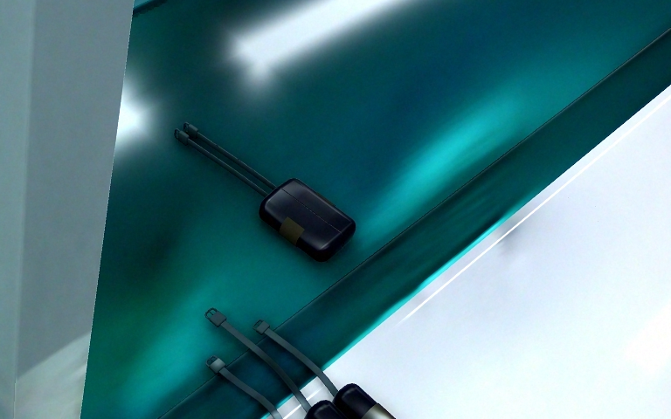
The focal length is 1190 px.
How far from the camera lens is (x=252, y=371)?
1.053 meters

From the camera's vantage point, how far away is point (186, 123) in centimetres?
122.2

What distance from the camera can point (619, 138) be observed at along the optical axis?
137.0 cm

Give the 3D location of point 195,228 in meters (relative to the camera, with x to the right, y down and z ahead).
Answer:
(-0.136, 0.018, 1.153)

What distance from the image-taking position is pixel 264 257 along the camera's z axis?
1150 mm

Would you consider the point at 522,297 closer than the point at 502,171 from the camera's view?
Yes

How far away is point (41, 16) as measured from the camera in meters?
0.451

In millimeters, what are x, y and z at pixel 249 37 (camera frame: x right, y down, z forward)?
(-98, -195, 1349)

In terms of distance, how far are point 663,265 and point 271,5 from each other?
0.535 metres

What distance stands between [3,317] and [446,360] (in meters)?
0.577

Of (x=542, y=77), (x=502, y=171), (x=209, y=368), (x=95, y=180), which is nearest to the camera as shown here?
(x=95, y=180)

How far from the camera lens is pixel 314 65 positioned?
4.412 feet

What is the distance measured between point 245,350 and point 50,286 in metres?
0.490

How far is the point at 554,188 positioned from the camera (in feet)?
4.236

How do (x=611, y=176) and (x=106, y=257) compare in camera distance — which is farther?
(x=611, y=176)

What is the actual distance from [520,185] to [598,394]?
0.858 feet

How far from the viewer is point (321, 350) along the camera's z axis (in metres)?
1.085

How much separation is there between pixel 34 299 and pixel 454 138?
2.591ft

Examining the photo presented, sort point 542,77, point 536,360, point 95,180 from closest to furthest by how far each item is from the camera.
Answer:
point 95,180, point 536,360, point 542,77

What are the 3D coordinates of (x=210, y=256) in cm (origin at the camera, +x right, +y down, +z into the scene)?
(-12.0, 4.5, 113.6)

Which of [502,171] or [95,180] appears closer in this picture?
[95,180]

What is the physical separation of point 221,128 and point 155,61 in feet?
0.377

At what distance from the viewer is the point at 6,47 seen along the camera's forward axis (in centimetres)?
47.1
